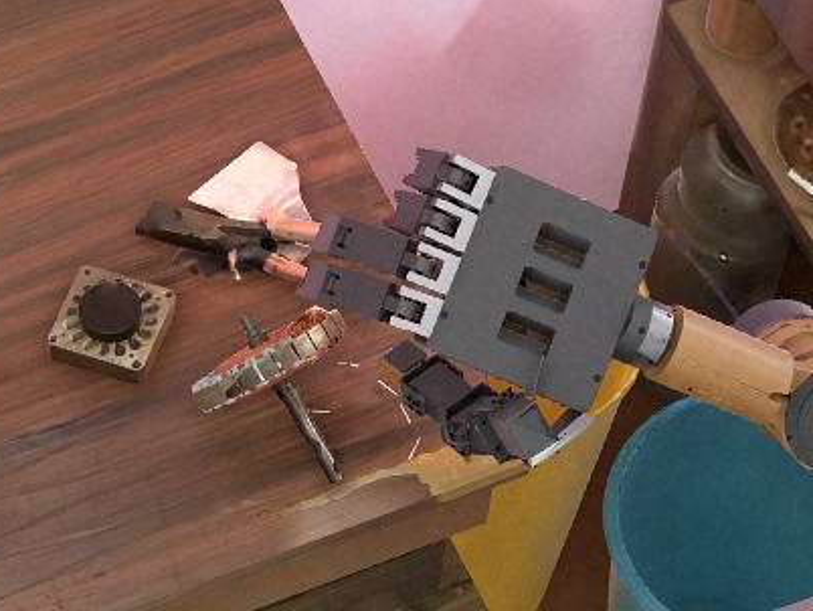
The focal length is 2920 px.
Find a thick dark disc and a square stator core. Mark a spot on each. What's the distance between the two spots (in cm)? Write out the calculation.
Thick dark disc: pixel (106, 316), depth ≈ 214.6 cm
Square stator core: pixel (98, 359), depth ≈ 214.2 cm
Gap in the image plane ≈ 3.2 cm
Depth gap = 214.6 - 214.2 = 0.4 cm
Straight-line distance = √(gap in the image plane² + depth gap²) = √(3.2² + 0.4²) = 3.2 cm
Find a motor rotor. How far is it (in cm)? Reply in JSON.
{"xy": [282, 359], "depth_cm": 204.8}
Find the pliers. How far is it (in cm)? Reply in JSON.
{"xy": [245, 239], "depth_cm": 221.7}
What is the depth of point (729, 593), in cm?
299.3
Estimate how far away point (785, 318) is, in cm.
198.2
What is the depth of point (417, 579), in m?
2.244
